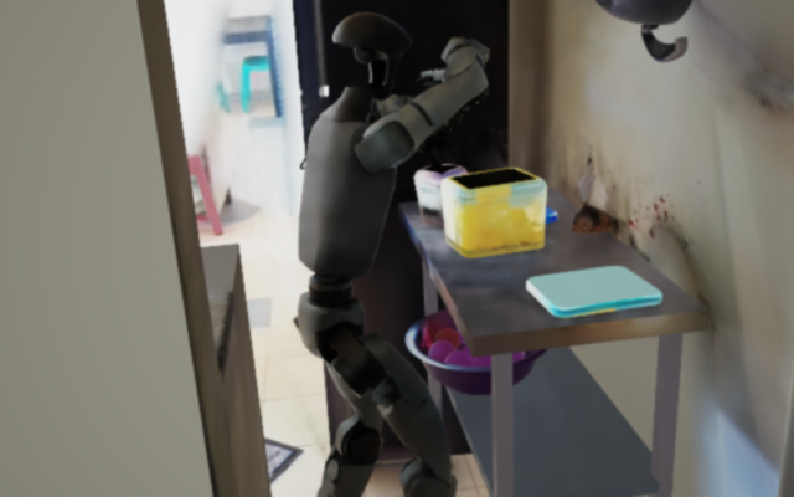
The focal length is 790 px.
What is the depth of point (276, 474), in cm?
227.1
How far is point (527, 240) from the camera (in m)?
1.611
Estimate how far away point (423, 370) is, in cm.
219.7
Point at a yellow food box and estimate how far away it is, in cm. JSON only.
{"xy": [517, 201], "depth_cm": 157.4}
